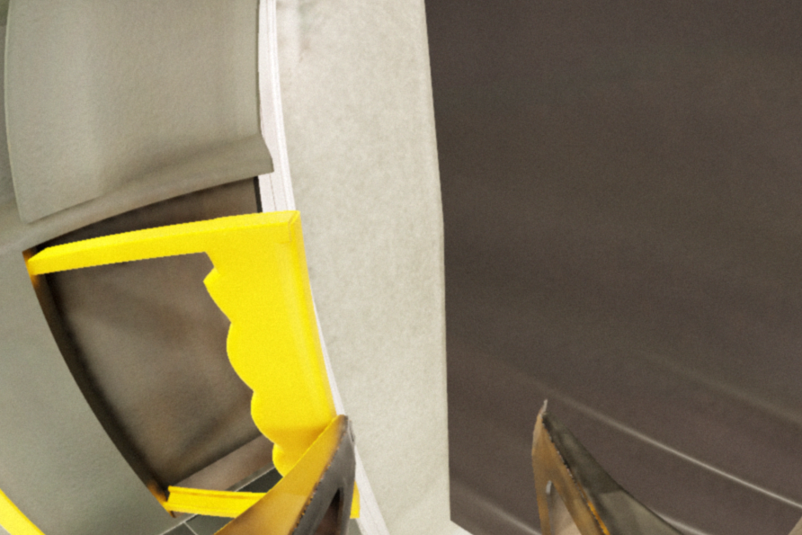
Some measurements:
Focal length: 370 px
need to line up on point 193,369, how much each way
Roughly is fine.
Left by 9 centimetres, up by 0 centimetres.

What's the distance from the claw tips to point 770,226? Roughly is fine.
40 centimetres.

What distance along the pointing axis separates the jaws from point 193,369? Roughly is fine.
2 centimetres.

